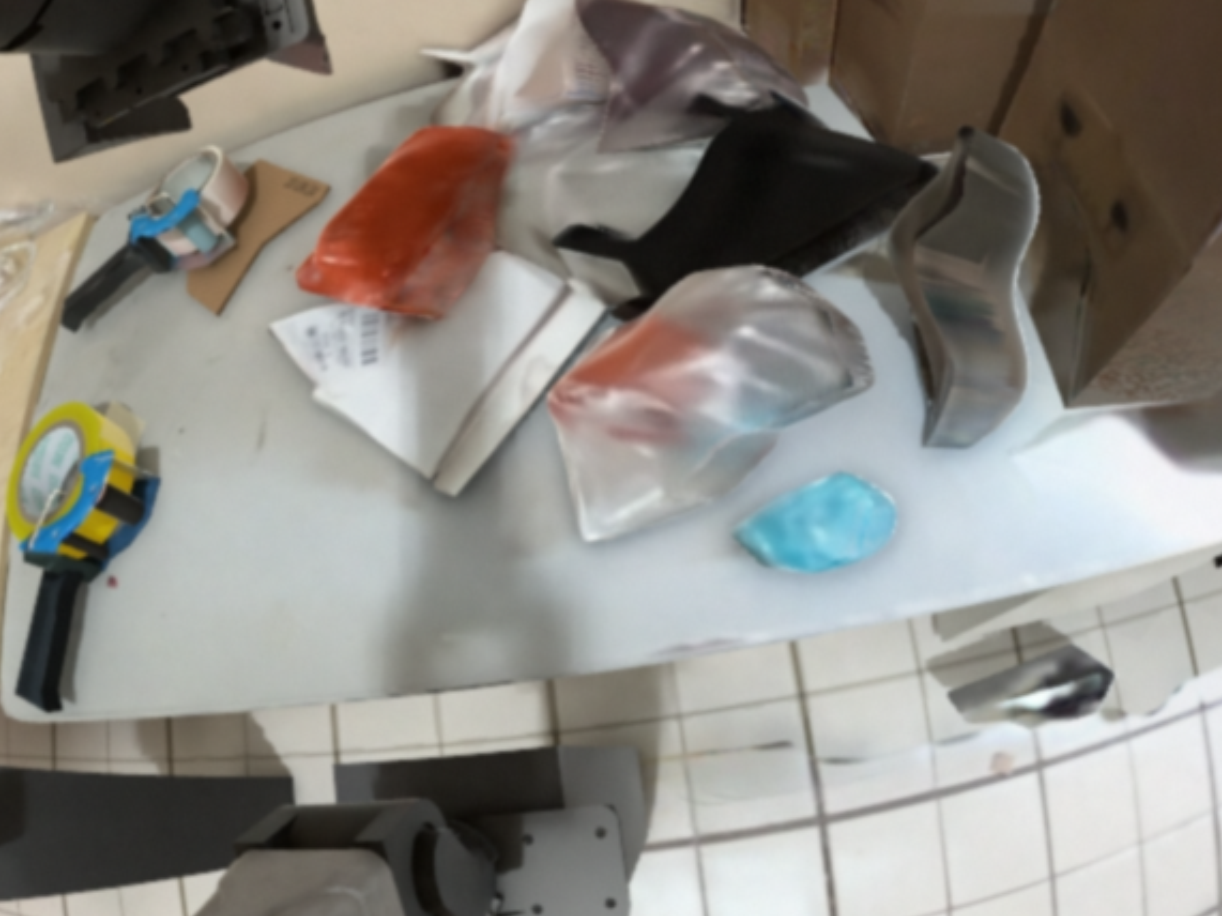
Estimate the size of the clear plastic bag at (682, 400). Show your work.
Physical size: about 18.4 cm
Endpoints: (569, 475), (832, 303)
Size in pixels = sqrt((832 - 569)^2 + (475 - 303)^2) = 314 px
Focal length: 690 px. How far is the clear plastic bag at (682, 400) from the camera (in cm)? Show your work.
Distance = focal length * physical size / size in pixels = 690 * 18.4 / 314 = 40.4 cm
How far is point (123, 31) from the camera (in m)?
0.141
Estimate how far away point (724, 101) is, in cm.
43.4
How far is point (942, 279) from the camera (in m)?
0.321
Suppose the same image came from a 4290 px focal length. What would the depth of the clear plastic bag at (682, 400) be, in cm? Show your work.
Distance = focal length * physical size / size in pixels = 4290 * 18.4 / 314 = 251.4 cm
